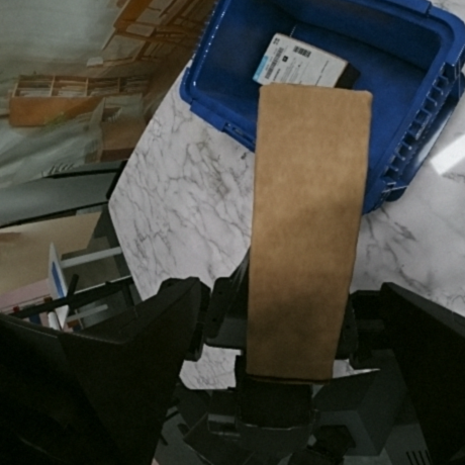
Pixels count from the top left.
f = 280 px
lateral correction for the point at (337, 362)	right 4 inches
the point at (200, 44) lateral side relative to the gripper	left
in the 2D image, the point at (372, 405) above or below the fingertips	below
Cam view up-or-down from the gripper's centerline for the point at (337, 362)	down
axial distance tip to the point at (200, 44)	11 inches
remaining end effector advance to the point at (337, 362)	10 inches
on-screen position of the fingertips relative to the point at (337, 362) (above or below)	above
